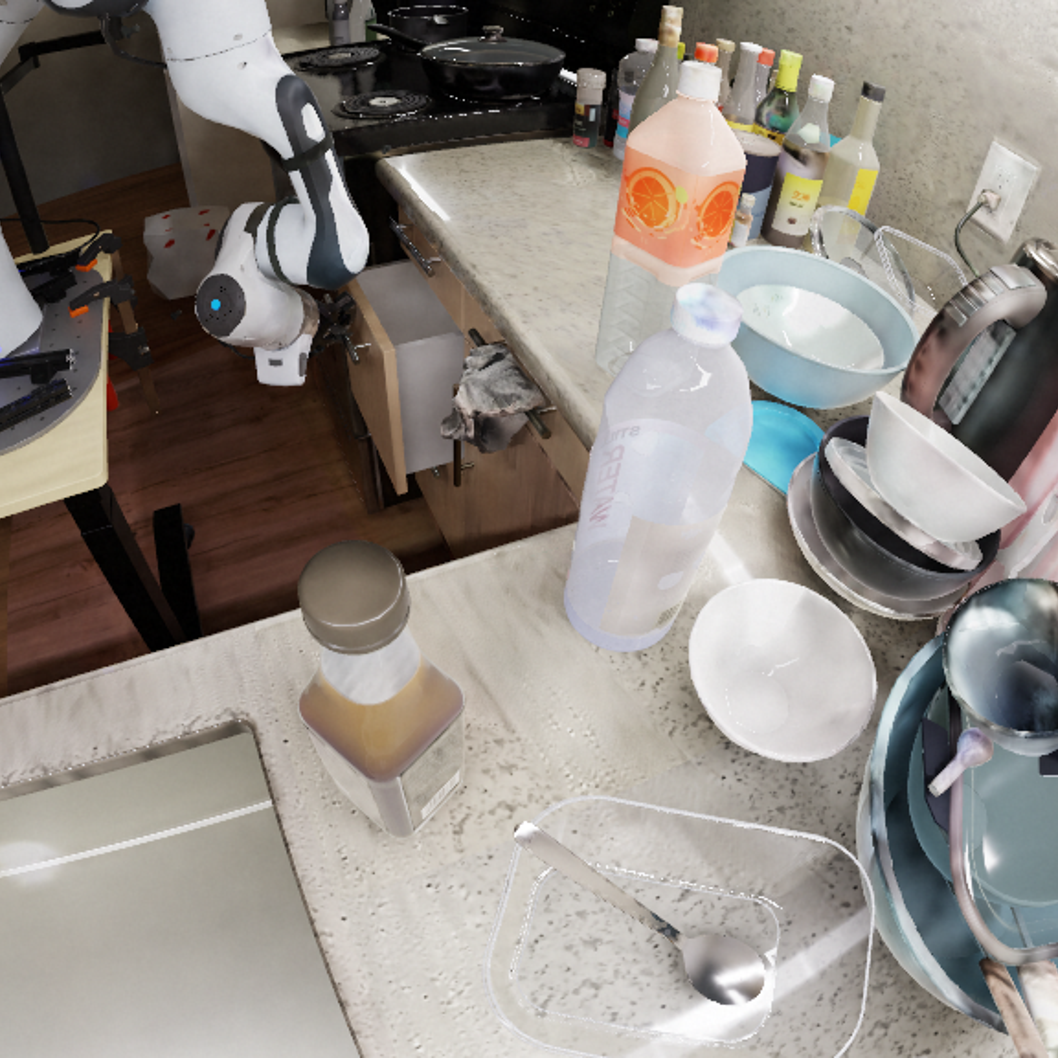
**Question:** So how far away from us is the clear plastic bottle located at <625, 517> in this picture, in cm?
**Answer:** approximately 36 centimetres

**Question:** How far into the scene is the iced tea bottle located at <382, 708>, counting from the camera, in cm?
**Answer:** approximately 27 centimetres

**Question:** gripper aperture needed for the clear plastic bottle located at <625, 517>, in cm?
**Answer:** approximately 8 centimetres

